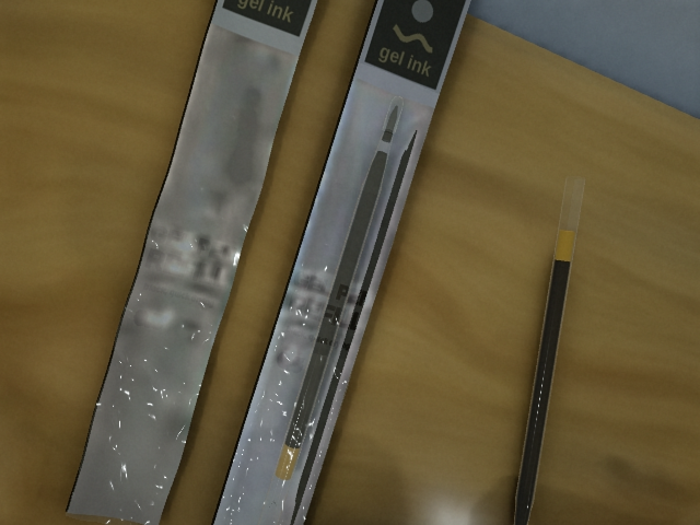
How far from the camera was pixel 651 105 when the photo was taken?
0.532ft

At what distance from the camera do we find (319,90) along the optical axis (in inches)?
5.65

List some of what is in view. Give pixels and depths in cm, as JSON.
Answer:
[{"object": "empty refill packet", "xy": [228, 126], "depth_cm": 13.6}, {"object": "pen refill", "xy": [545, 356], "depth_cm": 15.7}]

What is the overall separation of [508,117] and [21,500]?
179 mm

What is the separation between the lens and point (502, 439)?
0.16 m

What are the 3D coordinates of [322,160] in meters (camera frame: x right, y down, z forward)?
(-0.008, -0.030, 0.145)

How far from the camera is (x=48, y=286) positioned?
5.30 inches

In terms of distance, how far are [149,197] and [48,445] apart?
0.244 ft

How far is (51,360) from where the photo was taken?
0.14m

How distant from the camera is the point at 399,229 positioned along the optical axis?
150mm

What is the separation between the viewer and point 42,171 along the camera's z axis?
13.3cm

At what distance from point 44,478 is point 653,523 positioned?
0.645ft

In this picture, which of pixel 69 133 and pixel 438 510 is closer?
pixel 69 133

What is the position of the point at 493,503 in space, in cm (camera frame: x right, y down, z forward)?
(4.7, 7.9, 16.2)

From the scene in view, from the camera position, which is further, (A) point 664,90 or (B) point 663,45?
(A) point 664,90

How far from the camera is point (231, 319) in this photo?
0.14 m

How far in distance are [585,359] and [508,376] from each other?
28mm
